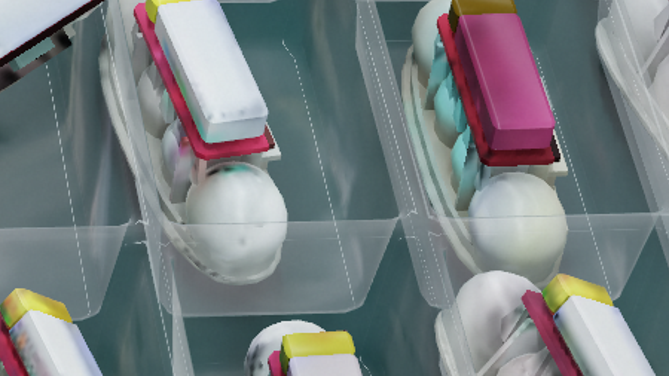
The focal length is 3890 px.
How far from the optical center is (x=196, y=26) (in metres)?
0.612

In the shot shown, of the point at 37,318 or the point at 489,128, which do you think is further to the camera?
the point at 489,128

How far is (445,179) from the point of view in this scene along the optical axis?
629mm

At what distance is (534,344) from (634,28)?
81 millimetres

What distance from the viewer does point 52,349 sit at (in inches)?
21.82

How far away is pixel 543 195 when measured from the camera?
61.2 cm

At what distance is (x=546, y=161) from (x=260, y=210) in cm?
4.7

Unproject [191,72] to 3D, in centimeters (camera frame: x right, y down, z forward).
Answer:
(-2.2, -1.8, 60.5)

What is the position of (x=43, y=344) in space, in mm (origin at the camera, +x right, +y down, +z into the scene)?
(-41, 22, 555)

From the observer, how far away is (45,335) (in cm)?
55.6

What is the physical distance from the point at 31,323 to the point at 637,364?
0.089 m

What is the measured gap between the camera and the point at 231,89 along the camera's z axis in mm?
603

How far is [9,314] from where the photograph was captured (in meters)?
0.561

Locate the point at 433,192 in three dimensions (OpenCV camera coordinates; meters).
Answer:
(0.016, 0.001, 0.626)

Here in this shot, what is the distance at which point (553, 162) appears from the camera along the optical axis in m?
0.623

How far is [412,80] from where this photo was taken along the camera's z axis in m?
0.641

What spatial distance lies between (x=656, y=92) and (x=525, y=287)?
63 millimetres

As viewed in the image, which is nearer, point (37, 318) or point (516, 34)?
point (37, 318)

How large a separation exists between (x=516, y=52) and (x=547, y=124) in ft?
0.053
